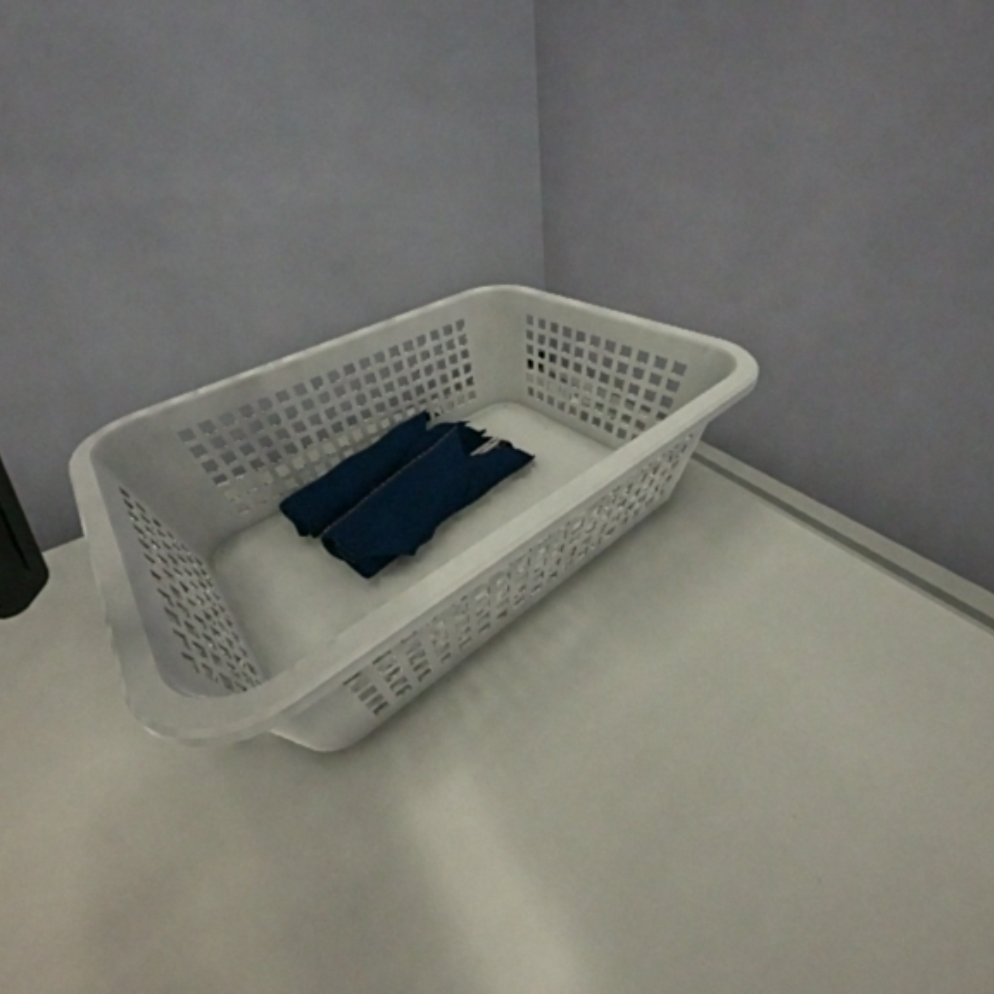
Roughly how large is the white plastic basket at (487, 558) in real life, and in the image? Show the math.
True span: about 31.6 cm
Edge pixels: (107, 628), (748, 393)
Span in the image = sqrt((748 - 107)^2 + (628 - 393)^2) = 683 px
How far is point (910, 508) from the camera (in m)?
0.32
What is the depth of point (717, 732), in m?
0.23
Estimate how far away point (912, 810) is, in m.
0.20
